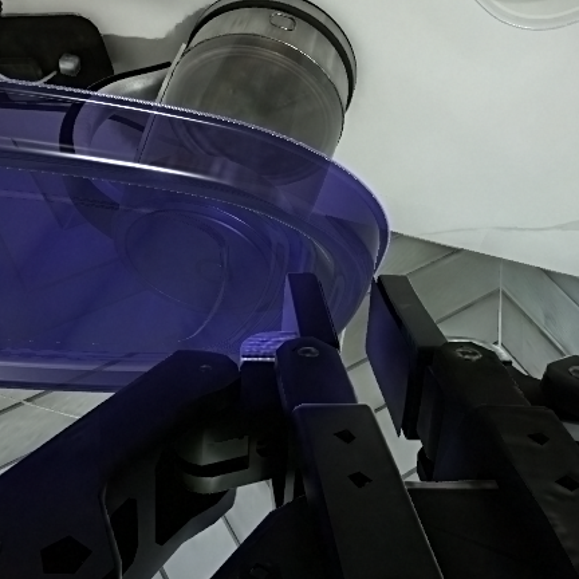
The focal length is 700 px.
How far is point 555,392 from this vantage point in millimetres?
125

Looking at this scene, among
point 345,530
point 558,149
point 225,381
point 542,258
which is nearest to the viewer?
point 345,530

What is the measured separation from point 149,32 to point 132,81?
0.089m

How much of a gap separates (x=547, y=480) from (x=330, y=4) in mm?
541

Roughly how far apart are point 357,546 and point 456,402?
0.043m

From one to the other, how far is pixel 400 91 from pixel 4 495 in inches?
23.09

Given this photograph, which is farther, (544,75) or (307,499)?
(544,75)

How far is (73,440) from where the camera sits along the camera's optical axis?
0.099 meters

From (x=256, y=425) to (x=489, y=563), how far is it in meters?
0.045

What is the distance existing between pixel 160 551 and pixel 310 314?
0.181 feet

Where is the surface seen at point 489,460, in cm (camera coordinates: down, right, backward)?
(2.4, 2.8, -10.2)

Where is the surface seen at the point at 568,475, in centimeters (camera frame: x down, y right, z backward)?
(2.3, 3.5, -9.3)

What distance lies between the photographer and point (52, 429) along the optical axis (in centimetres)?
58.7

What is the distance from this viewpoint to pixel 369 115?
0.650 m

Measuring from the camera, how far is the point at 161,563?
0.114m

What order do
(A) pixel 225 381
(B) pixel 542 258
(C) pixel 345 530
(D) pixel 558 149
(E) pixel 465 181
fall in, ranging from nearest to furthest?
(C) pixel 345 530 < (A) pixel 225 381 < (D) pixel 558 149 < (E) pixel 465 181 < (B) pixel 542 258

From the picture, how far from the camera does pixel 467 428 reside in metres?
0.112

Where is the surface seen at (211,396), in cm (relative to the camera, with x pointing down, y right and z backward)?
(1.7, -1.2, -11.2)

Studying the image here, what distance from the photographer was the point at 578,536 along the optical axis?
0.083 m

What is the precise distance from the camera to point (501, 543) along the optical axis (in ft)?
0.298

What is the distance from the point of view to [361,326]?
0.689 metres

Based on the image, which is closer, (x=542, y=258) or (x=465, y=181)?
(x=465, y=181)

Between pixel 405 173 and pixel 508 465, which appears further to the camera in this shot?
pixel 405 173
